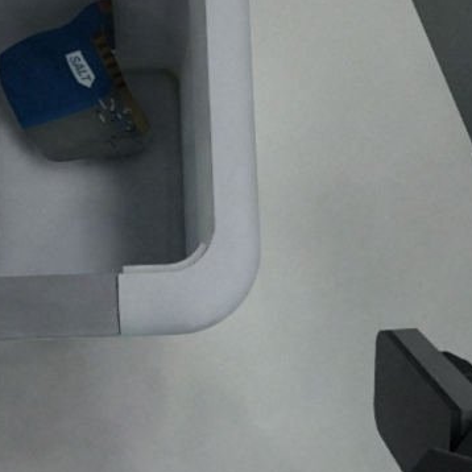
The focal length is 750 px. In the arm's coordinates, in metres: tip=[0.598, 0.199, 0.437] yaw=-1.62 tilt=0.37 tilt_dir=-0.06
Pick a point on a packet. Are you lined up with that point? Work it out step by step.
Packet: at (70, 59)
Where the gripper would land: (156, 344)
Gap right in the image ≈ -0.049 m
Gap up in the image ≈ 0.202 m
Image right, in the arm's axes = (cos(yaw), sin(yaw)) = (cos(-1.62), sin(-1.62)) = (-0.049, -0.999)
Image up, in the arm's axes = (-sin(yaw), cos(yaw)) = (0.999, -0.049)
Move = gap right × image right + gap up × image up = -0.049 × (-0.049, -0.999) + 0.202 × (0.999, -0.049) = (0.204, 0.039) m
Target = tip + move = (0.598, 0.199) + (0.204, 0.039) = (0.802, 0.238) m
Distance to move = √(0.204² + 0.039²) = 0.208 m
Lined up (within 0.02 m)? 0.208 ≥ 0.02, so no
